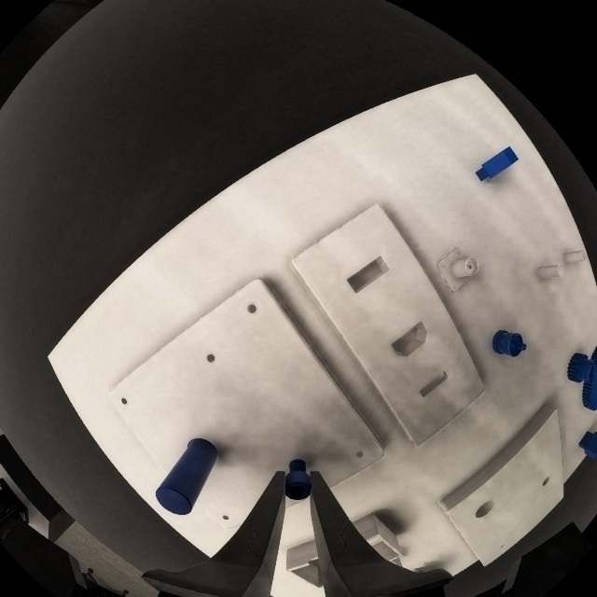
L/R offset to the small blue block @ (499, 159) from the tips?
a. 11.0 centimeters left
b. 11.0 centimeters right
b
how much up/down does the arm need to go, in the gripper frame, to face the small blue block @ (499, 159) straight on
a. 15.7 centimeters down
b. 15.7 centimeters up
b
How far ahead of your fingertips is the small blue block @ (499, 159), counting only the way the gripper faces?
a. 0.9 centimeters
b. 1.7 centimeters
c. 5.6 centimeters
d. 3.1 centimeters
d
